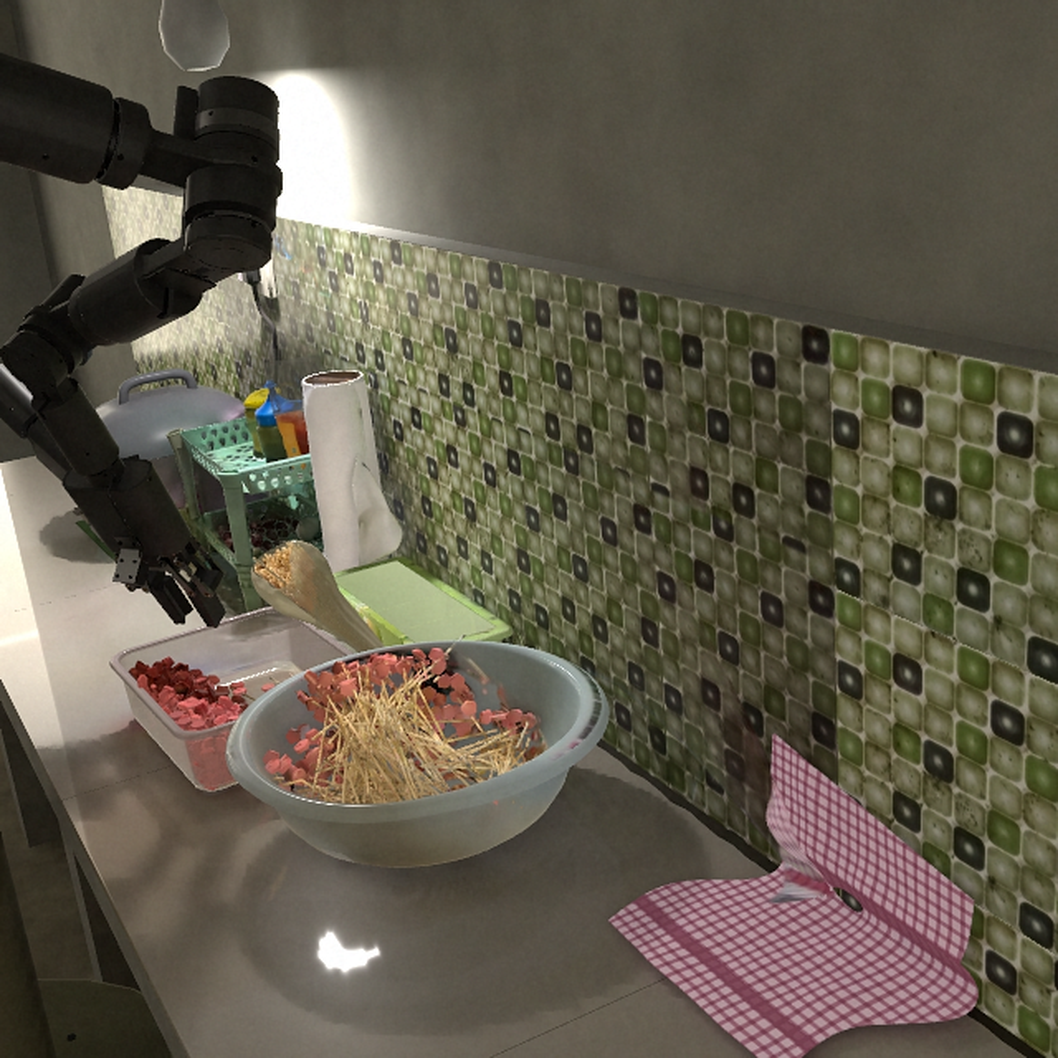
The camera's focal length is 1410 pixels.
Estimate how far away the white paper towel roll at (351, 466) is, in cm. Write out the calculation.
True size ≈ 25.7 cm
Endpoints: (339, 370), (365, 565)
Size in the image = √((365 − 339)² + (565 − 370)²) = 197 px
Distance from the camera = focal length × true size ÷ size in the image = 1410 × 25.7 ÷ 197 = 183.9 cm
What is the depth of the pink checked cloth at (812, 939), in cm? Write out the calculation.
True size ≈ 19.3 cm
Endpoints: (729, 1033), (901, 840)
Size in the image = √((901 − 729)² + (1033 − 840)²) = 259 px
Distance from the camera = focal length × true size ÷ size in the image = 1410 × 19.3 ÷ 259 = 105.1 cm
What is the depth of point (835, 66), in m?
0.99
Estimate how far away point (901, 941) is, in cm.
110.3
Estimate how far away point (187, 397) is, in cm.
217.8
